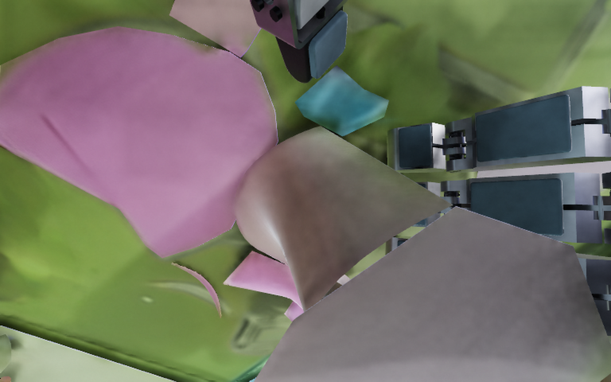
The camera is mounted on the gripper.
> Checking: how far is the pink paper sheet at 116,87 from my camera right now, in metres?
approx. 0.118 metres
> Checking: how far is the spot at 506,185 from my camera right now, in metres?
approx. 0.103 metres
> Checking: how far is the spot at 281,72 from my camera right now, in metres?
approx. 0.128 metres
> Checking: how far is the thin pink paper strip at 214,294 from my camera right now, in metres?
approx. 0.176 metres
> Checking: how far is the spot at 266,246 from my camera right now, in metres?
approx. 0.155 metres
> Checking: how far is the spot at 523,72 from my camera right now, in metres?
approx. 0.147 metres
